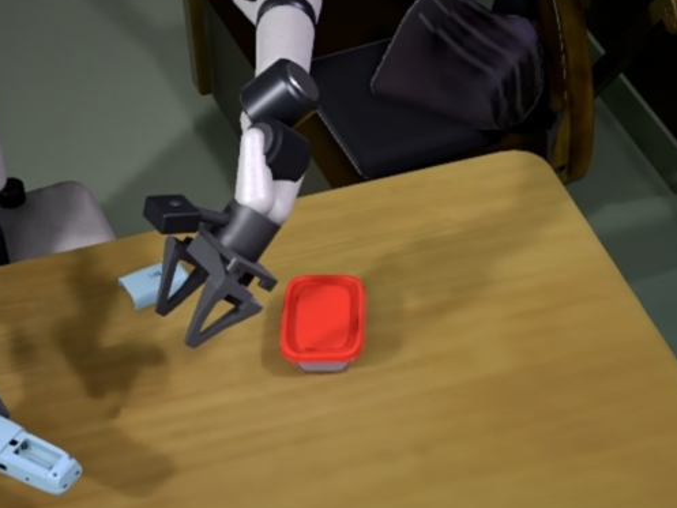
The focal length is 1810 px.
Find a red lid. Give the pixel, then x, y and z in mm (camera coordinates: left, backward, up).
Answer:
(323, 320), at (16, -1915, -71)

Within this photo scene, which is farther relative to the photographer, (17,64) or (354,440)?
(17,64)

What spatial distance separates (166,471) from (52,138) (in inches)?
50.19

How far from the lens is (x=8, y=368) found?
6.348ft

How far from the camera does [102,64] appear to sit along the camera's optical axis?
123.44 inches

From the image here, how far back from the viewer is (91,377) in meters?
1.92

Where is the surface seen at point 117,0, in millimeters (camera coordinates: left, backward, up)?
(402, -3286, 461)

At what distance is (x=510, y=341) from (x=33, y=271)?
547 millimetres

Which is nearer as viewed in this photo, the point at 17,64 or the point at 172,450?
the point at 172,450

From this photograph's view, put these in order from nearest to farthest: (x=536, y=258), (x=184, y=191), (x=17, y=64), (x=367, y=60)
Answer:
(x=536, y=258) → (x=367, y=60) → (x=184, y=191) → (x=17, y=64)

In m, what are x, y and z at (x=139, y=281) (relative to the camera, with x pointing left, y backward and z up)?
(0.220, -2.003, -0.030)

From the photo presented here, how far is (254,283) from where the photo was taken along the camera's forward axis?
6.622 feet

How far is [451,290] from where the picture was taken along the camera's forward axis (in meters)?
2.00

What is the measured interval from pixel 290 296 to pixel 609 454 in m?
0.38

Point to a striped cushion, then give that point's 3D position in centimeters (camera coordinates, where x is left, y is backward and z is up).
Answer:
[422,100], at (-11.9, -253.6, 21.6)

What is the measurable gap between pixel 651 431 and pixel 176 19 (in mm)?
1643

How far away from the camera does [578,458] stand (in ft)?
5.91

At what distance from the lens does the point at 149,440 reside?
6.058ft

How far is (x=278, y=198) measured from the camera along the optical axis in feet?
5.78
